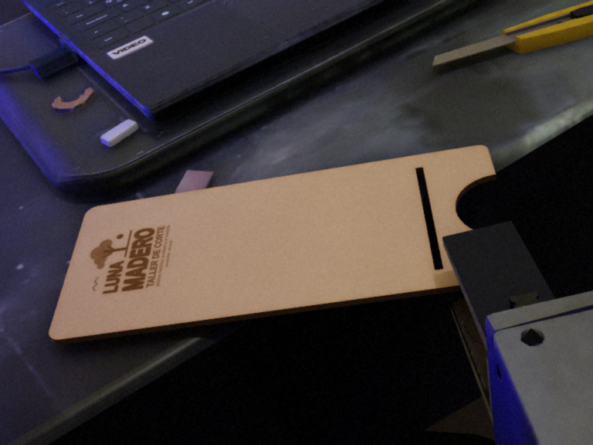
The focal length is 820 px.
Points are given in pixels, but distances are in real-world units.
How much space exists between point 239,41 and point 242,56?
1.9 centimetres

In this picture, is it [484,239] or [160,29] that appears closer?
[484,239]

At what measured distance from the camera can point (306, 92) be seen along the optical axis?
18.34 inches

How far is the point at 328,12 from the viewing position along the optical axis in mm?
469

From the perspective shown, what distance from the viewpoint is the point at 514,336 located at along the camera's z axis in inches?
7.79

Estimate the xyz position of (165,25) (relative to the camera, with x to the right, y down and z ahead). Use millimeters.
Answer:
(-80, -121, 504)

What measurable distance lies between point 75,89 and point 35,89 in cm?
3.0

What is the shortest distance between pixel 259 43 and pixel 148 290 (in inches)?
6.79

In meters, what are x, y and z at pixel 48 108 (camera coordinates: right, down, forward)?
(-0.148, -0.068, 0.486)

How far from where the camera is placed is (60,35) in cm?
53.2

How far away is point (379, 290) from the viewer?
323 mm

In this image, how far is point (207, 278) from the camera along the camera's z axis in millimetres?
348

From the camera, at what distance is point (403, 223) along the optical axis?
35.1 centimetres

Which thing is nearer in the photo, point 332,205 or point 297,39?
point 332,205

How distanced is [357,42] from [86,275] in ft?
0.68

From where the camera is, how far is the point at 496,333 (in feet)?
0.66

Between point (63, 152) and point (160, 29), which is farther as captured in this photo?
point (160, 29)
